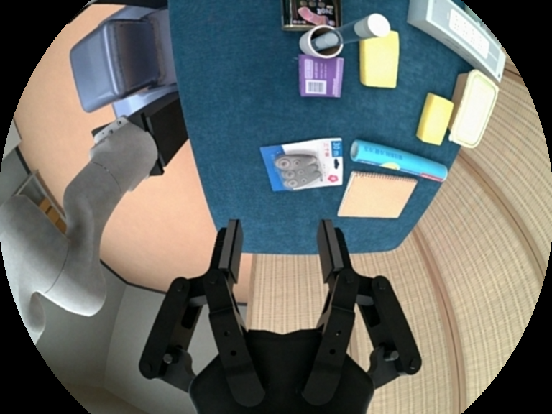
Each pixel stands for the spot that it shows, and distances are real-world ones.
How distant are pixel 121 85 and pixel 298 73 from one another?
37.2cm

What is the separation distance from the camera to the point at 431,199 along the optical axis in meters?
0.480

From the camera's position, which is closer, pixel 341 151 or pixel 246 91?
pixel 246 91

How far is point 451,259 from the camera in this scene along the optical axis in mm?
612

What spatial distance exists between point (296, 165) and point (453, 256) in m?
0.869

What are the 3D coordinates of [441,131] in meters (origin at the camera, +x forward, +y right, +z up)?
(0.288, 0.367, 0.168)

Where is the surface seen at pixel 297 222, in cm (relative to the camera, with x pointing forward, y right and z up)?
(56.6, 6.5, -4.6)

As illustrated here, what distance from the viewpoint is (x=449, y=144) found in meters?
0.338

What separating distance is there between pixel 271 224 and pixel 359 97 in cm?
41.8

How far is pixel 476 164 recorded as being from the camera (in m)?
0.493

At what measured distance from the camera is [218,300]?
8.1 cm

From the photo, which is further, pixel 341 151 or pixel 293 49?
pixel 341 151

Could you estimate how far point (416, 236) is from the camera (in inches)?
34.41

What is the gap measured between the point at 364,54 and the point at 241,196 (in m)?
0.426

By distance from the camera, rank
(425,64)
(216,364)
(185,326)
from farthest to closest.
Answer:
(425,64)
(185,326)
(216,364)

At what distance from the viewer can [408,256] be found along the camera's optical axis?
83.5 cm

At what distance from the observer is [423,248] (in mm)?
809
